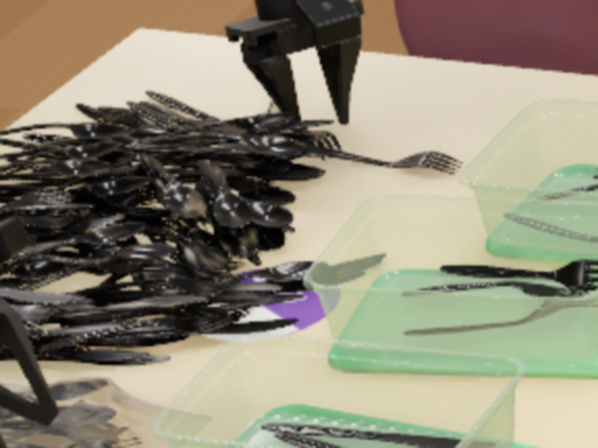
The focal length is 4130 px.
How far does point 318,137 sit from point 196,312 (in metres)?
0.305

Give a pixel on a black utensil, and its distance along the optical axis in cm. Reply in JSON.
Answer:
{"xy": [200, 285], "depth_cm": 310.9}

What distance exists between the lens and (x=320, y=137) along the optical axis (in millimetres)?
3374

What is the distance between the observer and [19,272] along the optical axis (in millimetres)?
3209

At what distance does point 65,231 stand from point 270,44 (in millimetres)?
240

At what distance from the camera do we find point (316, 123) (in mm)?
3306

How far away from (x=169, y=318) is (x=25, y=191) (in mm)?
289

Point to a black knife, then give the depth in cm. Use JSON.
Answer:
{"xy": [397, 438], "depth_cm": 289.8}

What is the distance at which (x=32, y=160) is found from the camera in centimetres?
332.9

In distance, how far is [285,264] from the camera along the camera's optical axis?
3.162 metres

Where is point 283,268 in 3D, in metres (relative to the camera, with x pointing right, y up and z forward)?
(-0.012, -0.034, 3.160)

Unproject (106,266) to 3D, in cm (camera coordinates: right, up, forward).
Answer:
(-14.7, -3.3, 315.8)

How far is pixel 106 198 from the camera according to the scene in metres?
3.265

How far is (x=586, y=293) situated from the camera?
3043mm

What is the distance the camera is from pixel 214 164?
3.343 metres
